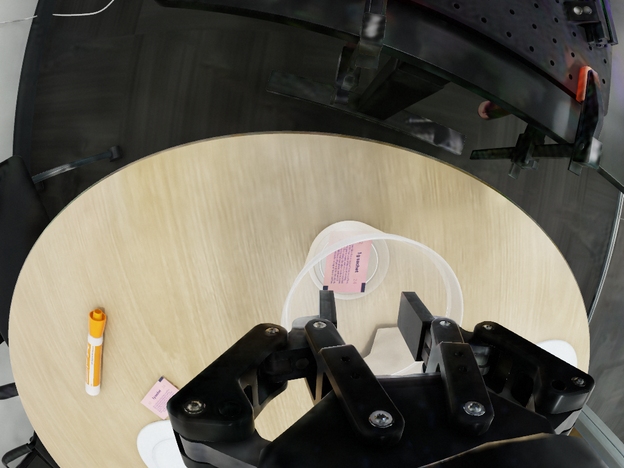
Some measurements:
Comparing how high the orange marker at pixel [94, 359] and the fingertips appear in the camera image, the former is lower.
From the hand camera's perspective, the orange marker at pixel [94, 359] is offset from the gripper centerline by 10.9 cm down.
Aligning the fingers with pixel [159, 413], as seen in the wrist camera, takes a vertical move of 18.6 cm down.
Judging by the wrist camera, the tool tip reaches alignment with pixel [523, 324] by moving down.
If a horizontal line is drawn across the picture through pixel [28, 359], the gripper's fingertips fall above it.
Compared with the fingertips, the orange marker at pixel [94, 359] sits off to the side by 25.8 cm to the left.
